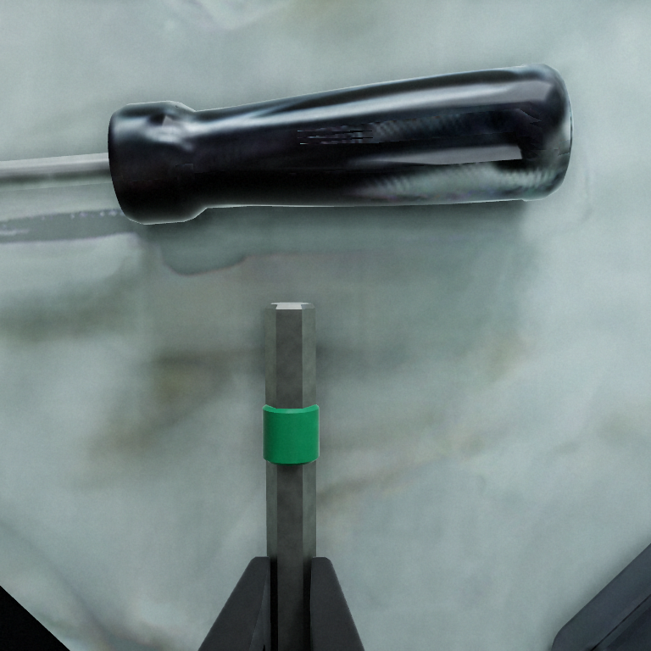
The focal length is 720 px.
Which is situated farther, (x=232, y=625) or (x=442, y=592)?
(x=442, y=592)

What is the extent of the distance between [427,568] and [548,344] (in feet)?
0.19

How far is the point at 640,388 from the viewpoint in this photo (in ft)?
0.53

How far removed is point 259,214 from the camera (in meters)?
0.16

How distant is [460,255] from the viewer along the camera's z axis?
159 mm

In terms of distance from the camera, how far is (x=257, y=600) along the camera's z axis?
11.5cm

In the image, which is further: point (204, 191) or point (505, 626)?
point (505, 626)

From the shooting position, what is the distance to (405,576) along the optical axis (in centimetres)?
16.6

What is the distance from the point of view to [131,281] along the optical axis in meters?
0.16

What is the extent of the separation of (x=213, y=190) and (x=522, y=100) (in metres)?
0.06

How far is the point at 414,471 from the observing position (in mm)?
163

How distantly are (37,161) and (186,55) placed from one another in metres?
0.04

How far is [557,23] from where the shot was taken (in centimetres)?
15.5

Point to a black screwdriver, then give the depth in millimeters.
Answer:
(460, 150), 134 millimeters

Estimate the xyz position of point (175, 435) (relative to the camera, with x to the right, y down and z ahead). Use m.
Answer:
(-0.034, 0.025, 0.163)

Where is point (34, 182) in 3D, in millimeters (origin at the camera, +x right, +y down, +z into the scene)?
(-59, -29, 145)

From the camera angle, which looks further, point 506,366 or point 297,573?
point 506,366

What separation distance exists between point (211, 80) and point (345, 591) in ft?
0.39
